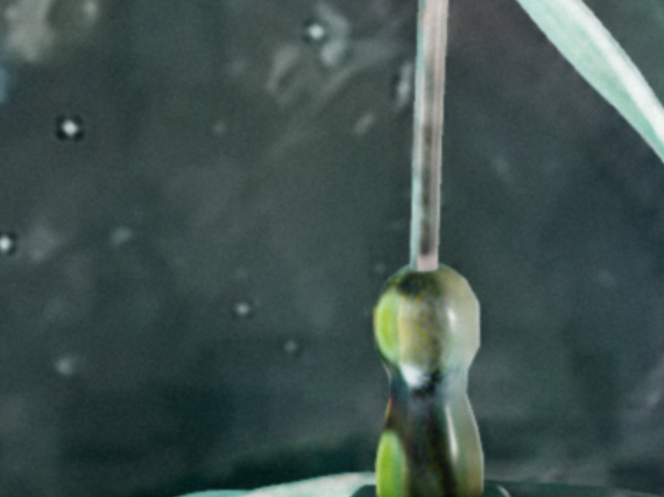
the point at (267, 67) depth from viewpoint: 19.8 cm
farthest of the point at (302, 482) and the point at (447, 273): the point at (302, 482)
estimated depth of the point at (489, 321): 20.5 cm
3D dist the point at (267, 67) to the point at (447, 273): 6.9 cm
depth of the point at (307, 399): 21.2 cm
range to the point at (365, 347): 20.9 cm
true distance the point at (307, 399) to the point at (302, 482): 1.5 cm
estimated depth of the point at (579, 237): 19.9 cm
